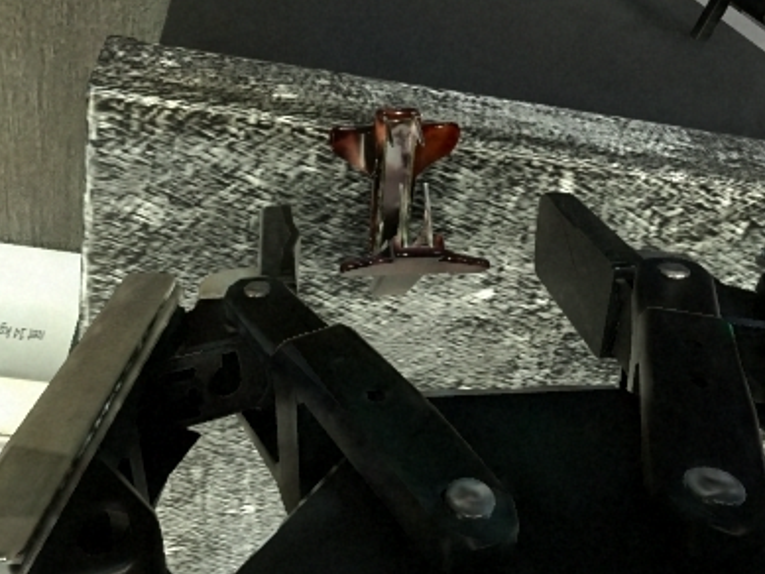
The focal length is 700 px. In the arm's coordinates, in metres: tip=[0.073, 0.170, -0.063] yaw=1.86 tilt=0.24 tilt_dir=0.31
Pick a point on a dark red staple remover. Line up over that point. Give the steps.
Dark red staple remover: pixel (394, 179)
Where the gripper would land: (392, 159)
Error right in the image ≈ 0.001 m
Error up in the image ≈ -0.007 m
Image right, in the arm's axes = (cos(yaw), sin(yaw)) = (cos(1.86), sin(1.86)) = (-0.285, 0.958)
Image up, in the arm's axes = (-sin(yaw), cos(yaw)) = (-0.958, -0.285)
Move = error right * image right + error up * image up = 0.001 * (-0.285, 0.958) + (-0.007) * (-0.958, -0.285) = (0.006, 0.003) m
Target = tip + move = (0.073, 0.170) + (0.006, 0.003) = (0.079, 0.173) m
Distance to move = sqrt(0.006^2 + 0.003^2) = 0.007 m
Already lined up (within 0.02 m)? 0.007 < 0.02, so yes
